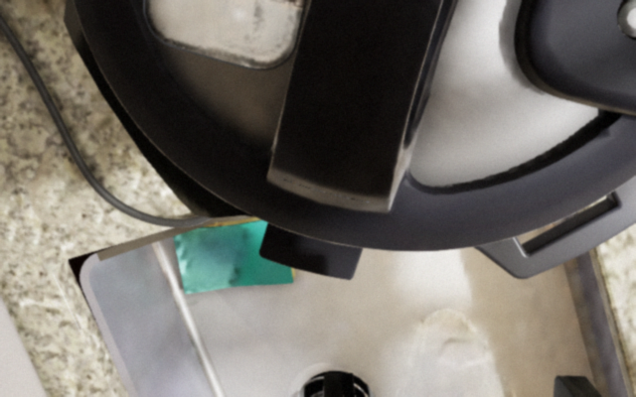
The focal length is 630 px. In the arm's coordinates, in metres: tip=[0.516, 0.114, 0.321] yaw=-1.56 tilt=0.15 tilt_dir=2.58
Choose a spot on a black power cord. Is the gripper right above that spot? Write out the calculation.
Black power cord: pixel (85, 172)
Going straight down, the gripper lands at: (400, 151)
Error right in the image ≈ -0.231 m
Error up in the image ≈ -0.002 m
Image right, in the arm's axes = (cos(yaw), sin(yaw)) = (cos(-1.56), sin(-1.56)) = (0.011, -1.000)
Image up, in the arm's axes = (-sin(yaw), cos(yaw)) = (1.000, 0.011)
Move = error right × image right + error up × image up = -0.231 × (0.011, -1.000) + (-0.002) × (1.000, 0.011) = (-0.005, 0.231) m
Target = tip + move = (0.516, 0.114) + (-0.005, 0.231) = (0.511, 0.345) m
Distance to move = √((-0.005)² + 0.231²) = 0.231 m
Lined up (within 0.02 m)? 0.231 ≥ 0.02, so no
